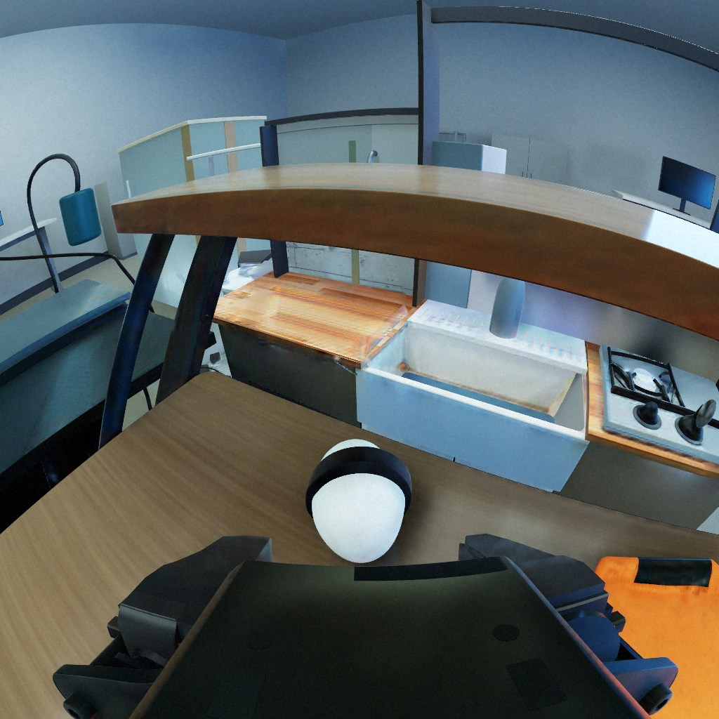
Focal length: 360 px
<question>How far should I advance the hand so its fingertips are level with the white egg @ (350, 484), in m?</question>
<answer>0.026 meters more.</answer>
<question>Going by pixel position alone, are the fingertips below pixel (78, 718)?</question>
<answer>No.</answer>
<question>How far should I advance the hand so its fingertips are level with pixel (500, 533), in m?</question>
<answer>0.043 meters more.</answer>
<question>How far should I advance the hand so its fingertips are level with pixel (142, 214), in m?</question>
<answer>0.022 meters more.</answer>
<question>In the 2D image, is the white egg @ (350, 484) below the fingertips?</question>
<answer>No.</answer>
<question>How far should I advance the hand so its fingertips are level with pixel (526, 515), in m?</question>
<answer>0.048 meters more.</answer>
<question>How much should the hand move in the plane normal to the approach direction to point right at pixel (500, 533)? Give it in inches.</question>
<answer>Move 2.3 inches right and 0.5 inches down.</answer>
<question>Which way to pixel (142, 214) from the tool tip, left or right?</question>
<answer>Looks like left.</answer>
